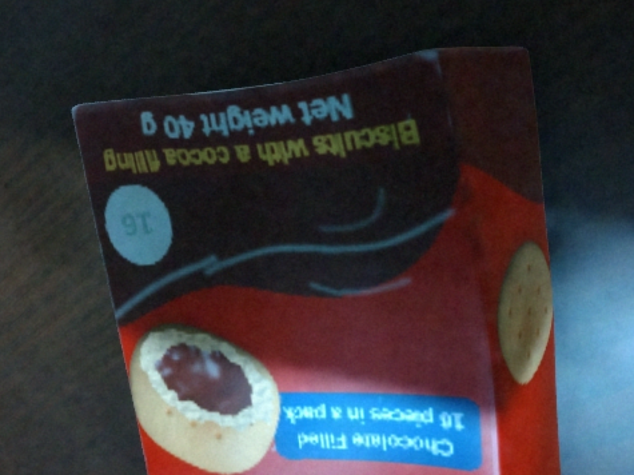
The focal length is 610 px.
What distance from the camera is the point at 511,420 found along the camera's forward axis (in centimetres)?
8.2

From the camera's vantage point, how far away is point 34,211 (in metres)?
0.146

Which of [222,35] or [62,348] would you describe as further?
[62,348]

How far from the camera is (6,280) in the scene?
0.153m

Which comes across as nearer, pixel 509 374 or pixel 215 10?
pixel 509 374

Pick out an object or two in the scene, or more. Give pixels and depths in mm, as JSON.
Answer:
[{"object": "red biscuit box", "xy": [239, 272], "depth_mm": 86}]

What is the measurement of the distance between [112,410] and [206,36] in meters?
0.093

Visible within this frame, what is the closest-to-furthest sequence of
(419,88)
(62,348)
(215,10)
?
(419,88) < (215,10) < (62,348)

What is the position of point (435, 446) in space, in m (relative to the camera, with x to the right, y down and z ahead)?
(0.016, 0.029, 0.083)

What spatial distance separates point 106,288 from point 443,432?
0.306ft

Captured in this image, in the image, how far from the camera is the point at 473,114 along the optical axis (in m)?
0.079

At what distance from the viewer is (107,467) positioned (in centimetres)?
15.7

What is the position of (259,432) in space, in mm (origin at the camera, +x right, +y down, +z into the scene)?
(-8, 29, 90)

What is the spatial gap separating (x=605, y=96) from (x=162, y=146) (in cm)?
7.6

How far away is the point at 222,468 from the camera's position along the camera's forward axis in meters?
0.093

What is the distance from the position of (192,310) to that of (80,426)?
89 millimetres

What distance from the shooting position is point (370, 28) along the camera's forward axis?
4.53 inches

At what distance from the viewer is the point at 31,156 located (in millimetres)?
143
